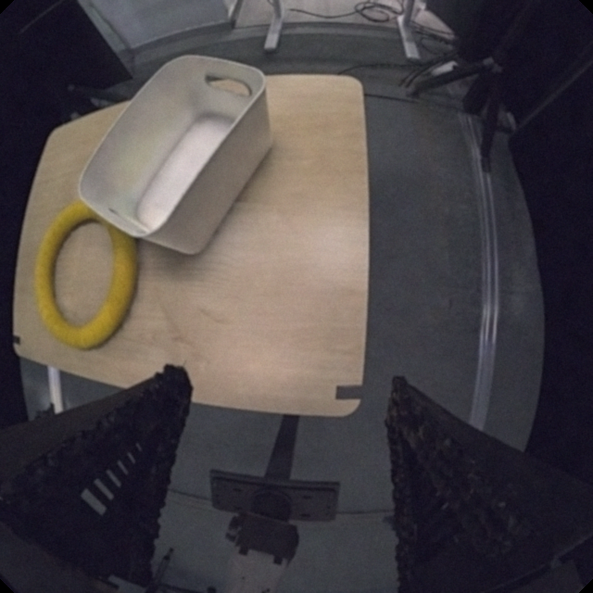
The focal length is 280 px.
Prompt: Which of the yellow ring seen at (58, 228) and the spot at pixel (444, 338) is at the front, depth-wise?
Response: yellow ring seen at (58, 228)

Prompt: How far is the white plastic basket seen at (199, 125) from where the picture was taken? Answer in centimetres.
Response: 42.6

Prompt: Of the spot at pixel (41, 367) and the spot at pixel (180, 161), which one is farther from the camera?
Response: spot at pixel (41, 367)

